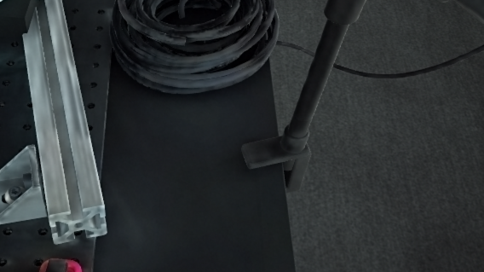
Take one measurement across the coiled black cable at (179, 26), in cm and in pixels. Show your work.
True size ~ 16.1 cm
Edge pixels: (110, 40), (275, 9)
Size in the image = sqrt((275 - 110)**2 + (40 - 9)**2) = 168 px
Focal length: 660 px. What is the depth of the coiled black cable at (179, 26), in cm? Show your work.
Depth = focal length * true size / size in the image = 660 * 16.1 / 168 = 63.3 cm
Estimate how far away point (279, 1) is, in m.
2.04
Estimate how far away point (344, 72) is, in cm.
185.0
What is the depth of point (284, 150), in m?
0.56
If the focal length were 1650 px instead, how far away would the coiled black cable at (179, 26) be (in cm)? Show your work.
Depth = focal length * true size / size in the image = 1650 * 16.1 / 168 = 158.1 cm
